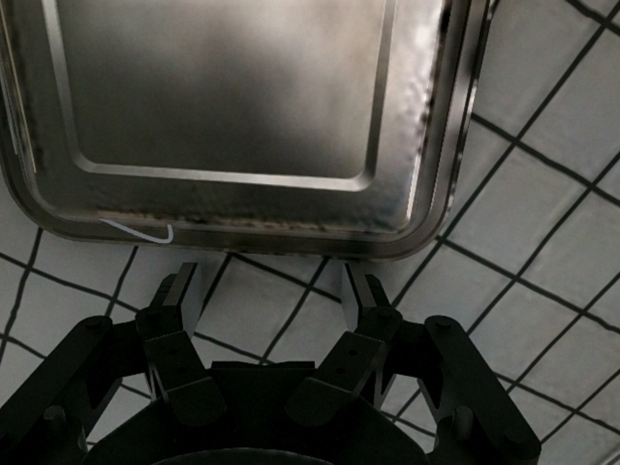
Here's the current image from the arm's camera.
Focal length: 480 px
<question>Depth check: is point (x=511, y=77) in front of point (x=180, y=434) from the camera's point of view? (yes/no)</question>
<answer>No</answer>
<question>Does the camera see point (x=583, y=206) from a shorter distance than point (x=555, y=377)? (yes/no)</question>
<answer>Yes</answer>
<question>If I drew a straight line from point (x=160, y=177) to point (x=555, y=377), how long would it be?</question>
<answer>20.5 cm</answer>
